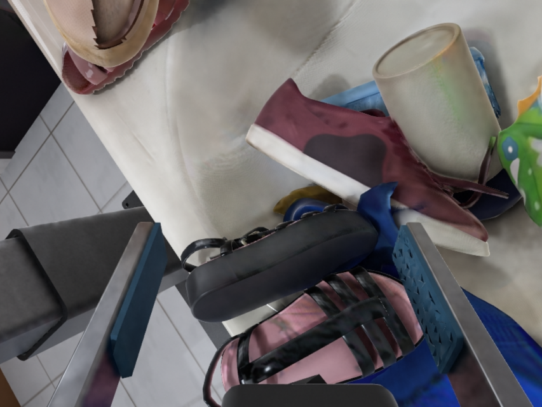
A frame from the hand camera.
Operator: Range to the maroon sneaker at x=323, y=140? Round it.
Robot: Estimated at 35 centimeters.
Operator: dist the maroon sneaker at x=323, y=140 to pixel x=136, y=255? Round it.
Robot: Roughly 26 centimeters.
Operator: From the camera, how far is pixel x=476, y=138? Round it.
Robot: About 32 centimeters from the camera.
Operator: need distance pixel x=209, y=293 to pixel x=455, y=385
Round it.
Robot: Close to 21 centimeters.
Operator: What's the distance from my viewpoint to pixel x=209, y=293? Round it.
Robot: It's roughly 29 centimeters from the lens.
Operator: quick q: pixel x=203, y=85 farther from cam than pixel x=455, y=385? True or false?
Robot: True
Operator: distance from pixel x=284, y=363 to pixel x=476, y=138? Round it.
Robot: I'd say 24 centimeters.
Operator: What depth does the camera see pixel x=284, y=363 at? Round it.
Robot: About 27 centimeters.
